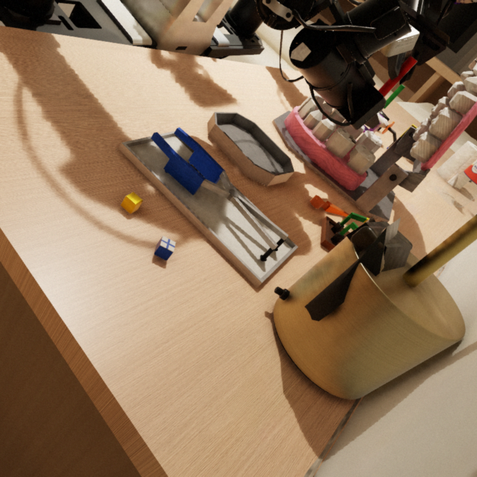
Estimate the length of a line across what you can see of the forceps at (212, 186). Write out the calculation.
Real size: about 17.7 cm
Opposite edges: (154, 132), (278, 247)
Size in the image = sqrt((278 - 154)^2 + (247 - 132)^2) = 169 px
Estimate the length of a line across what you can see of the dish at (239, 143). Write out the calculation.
Real size: about 13.6 cm
Opposite edges: (214, 112), (283, 182)
Size in the image = sqrt((283 - 214)^2 + (182 - 112)^2) = 98 px
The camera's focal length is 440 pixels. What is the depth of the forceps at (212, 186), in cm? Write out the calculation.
Distance = focal length * real size / size in the image = 440 * 17.7 / 169 = 46.1 cm
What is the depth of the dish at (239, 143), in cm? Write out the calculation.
Distance = focal length * real size / size in the image = 440 * 13.6 / 98 = 61.1 cm
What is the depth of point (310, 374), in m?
0.365
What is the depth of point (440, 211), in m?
0.925
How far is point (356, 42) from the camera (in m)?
0.477
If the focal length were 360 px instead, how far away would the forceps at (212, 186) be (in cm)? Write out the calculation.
Distance = focal length * real size / size in the image = 360 * 17.7 / 169 = 37.7 cm
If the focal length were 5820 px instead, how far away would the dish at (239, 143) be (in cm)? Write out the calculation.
Distance = focal length * real size / size in the image = 5820 * 13.6 / 98 = 807.7 cm
